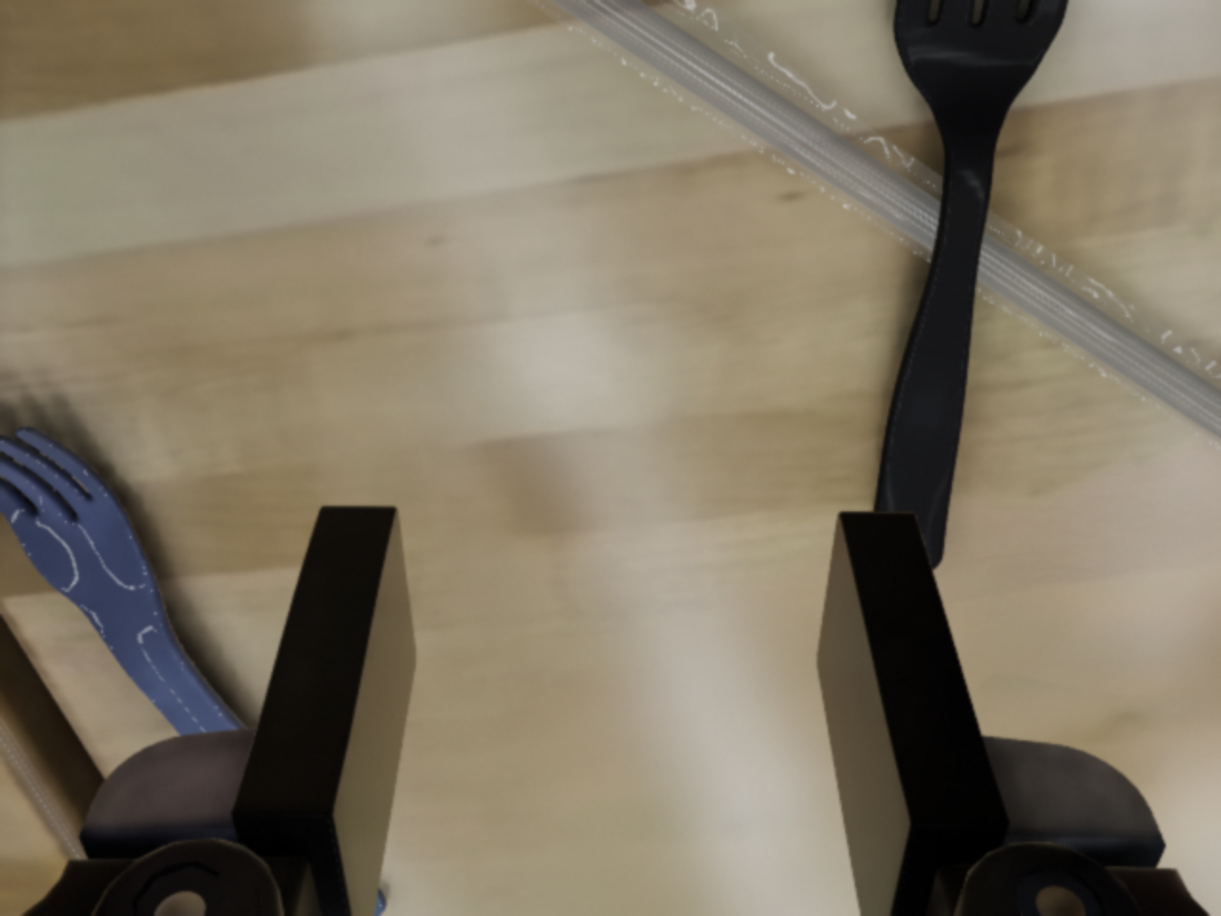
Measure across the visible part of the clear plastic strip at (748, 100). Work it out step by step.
Real size ≈ 1.5 cm
Edge pixels: (727, 133), (777, 57)
Apparent size = √((777 - 727)² + (133 - 57)²) = 91 px
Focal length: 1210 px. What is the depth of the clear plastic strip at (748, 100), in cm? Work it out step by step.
Depth = focal length × real size / apparent size = 1210 × 1.5 / 91 = 19.9 cm
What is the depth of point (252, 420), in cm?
24.8
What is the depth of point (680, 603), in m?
0.271
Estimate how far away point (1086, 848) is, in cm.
8.9
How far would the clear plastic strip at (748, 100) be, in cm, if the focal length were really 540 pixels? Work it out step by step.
Depth = focal length × real size / apparent size = 540 × 1.5 / 91 = 8.9 cm
